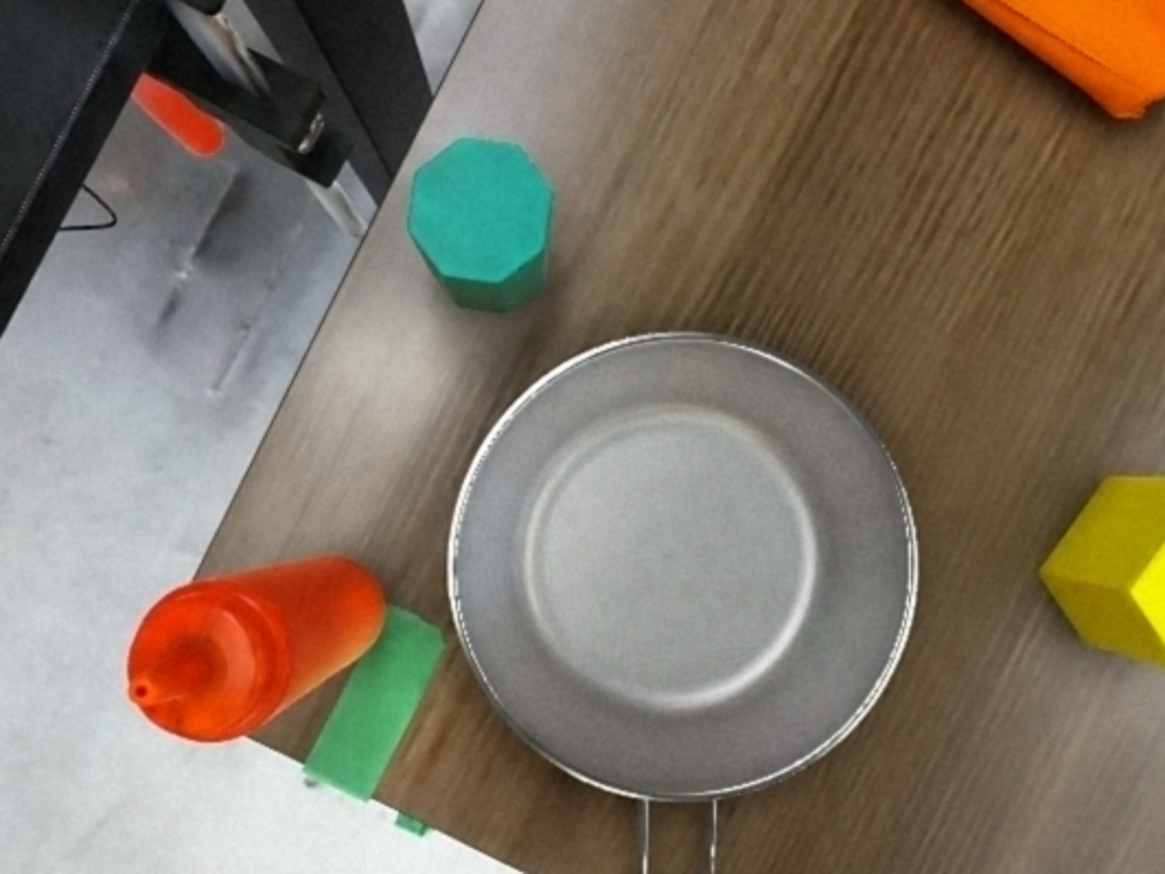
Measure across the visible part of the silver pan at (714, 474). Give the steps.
True size ~ 12.5 cm
Edges: (530, 745), (917, 555)
Size in pixels = sqrt((917 - 530)**2 + (745 - 555)**2) = 431 px
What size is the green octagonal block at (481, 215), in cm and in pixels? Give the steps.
True size ~ 5.0 cm
Edges: (468, 308), (492, 140)
Size in pixels = sqrt((492 - 468)**2 + (308 - 140)**2) = 170 px
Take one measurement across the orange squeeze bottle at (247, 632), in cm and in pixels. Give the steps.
True size ~ 3.3 cm
Edges: (210, 578), (294, 700)
Size in pixels = sqrt((294 - 210)**2 + (700 - 578)**2) = 148 px
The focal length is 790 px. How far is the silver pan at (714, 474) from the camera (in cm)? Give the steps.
Depth = focal length * true size / size in pixels = 790 * 12.5 / 431 = 22.9 cm
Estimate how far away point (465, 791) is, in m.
0.252
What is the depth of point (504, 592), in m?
0.242
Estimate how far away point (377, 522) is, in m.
0.250
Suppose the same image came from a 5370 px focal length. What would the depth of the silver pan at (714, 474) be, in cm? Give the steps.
Depth = focal length * true size / size in pixels = 5370 * 12.5 / 431 = 155.7 cm
